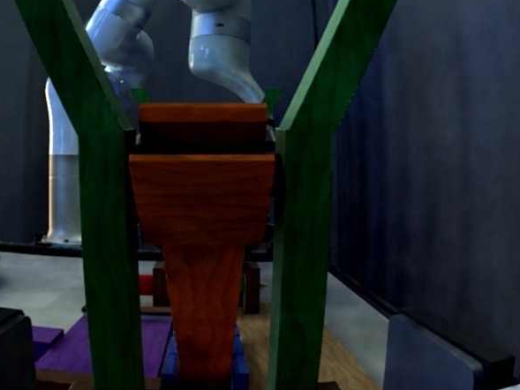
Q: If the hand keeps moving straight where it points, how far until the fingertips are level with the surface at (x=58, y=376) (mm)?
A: 83 mm
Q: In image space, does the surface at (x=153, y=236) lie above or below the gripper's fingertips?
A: above
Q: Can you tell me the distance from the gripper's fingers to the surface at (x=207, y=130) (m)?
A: 0.059 m
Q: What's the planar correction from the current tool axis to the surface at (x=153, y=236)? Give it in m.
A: 0.015 m left; 0.032 m up
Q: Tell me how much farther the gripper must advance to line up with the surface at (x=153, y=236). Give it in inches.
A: 0.3 in
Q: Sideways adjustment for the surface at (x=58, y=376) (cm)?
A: 6.9 cm left
